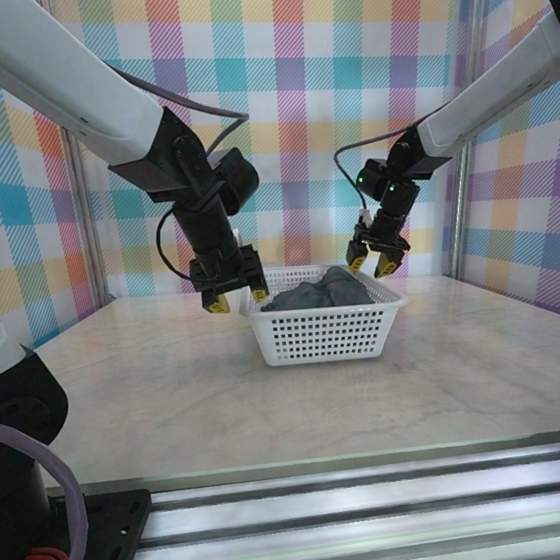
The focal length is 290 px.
Which is the far one, point 155,215 or point 144,82? Answer in a sentence.
Answer:
Ranking point 155,215 and point 144,82 by depth, the farther comes out as point 155,215.
What's the distance to the white plastic basket located at 274,356 from the camera position? I need it in centimeters. No need to be exact. Answer in a sentence.
Answer:
Judging by eye, the white plastic basket located at 274,356 is 46 centimeters from the camera.
Point 345,399 further away than point 67,133? (Y/N)
Answer:
N.
What is the distance between the camera and point 214,57? I need it in centimeters. No need to be exact. Answer in a sentence.
Answer:
From the viewpoint of this photo, point 214,57 is 84 centimeters away.
Estimate depth: point 6,138. I need it in centimeters. No need to be exact. Answer in a sentence.
Answer:
Seen from the camera, point 6,138 lies at a depth of 64 centimeters.
Find the distance between point 335,478 and the camera. I need it in centimeters. No need to be exact. Answer in a sentence.
Answer:
The estimated depth of point 335,478 from the camera is 28 centimeters.
How long would a straight line from the white plastic basket located at 274,356 to point 214,57 be? I need it in centimeters. No need to be exact. Answer in a sentence.
Answer:
The actual distance between the white plastic basket located at 274,356 and point 214,57 is close to 87 centimeters.
